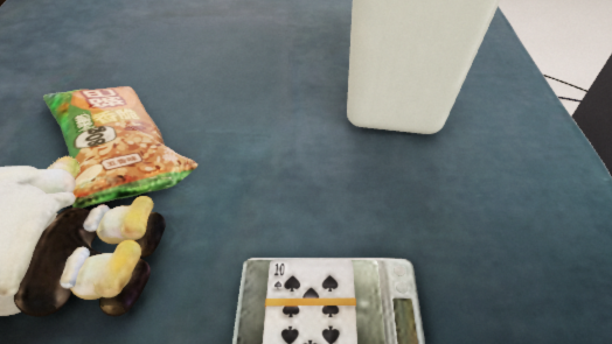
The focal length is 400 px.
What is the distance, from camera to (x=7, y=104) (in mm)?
451

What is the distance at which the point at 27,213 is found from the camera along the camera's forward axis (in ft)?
0.92

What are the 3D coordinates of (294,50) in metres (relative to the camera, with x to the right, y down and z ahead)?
(-0.013, -0.152, 0.503)

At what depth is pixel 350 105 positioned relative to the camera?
0.38 m

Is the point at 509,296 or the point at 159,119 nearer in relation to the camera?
the point at 509,296

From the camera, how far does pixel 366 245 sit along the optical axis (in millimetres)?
319

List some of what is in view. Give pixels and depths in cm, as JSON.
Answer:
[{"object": "colourful snack bag", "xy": [106, 146], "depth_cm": 36.8}]

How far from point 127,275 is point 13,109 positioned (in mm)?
295

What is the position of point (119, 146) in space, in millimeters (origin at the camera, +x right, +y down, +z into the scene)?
(-169, -23, 370)

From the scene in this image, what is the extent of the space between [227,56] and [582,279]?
1.421ft

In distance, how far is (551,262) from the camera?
302 mm

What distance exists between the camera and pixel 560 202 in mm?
339

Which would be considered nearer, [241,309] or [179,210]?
[241,309]

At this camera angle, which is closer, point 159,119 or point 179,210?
point 179,210

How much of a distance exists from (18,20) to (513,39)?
2.187ft

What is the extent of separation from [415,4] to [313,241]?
7.77 inches

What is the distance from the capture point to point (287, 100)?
440mm

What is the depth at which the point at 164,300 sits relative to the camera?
296mm
